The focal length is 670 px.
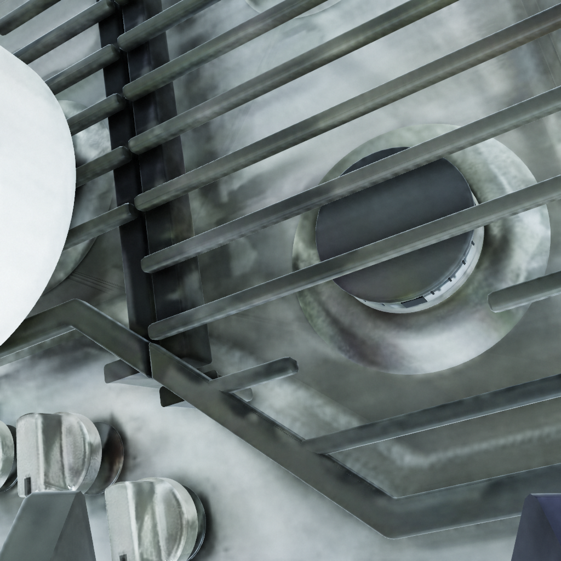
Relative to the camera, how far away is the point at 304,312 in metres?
0.350

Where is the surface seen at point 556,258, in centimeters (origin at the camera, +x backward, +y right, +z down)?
(-30.1, 12.3, -1.0)

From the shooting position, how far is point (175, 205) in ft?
1.146

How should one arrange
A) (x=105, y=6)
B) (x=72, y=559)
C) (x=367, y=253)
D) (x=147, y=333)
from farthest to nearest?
(x=105, y=6) → (x=147, y=333) → (x=367, y=253) → (x=72, y=559)

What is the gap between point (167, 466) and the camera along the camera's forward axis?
13.48 inches

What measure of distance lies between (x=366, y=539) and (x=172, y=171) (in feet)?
0.676

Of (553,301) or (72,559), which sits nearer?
(72,559)

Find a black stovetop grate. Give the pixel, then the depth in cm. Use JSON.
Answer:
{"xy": [176, 358], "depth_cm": 30.7}

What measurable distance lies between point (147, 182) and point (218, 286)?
0.071m

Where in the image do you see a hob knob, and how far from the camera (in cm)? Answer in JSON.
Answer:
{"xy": [77, 453], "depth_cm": 33.2}

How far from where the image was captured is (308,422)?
1.062 ft

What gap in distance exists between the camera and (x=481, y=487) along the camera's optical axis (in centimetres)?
23.1

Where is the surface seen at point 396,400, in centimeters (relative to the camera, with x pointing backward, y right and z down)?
(-31.6, 5.5, 5.6)

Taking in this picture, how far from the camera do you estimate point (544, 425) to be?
0.284 metres

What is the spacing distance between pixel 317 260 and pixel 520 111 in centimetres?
12.9

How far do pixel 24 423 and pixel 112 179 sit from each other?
17.7 cm

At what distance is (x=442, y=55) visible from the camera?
354mm

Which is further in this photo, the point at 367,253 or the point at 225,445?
the point at 225,445

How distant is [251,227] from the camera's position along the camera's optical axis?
1.002 feet
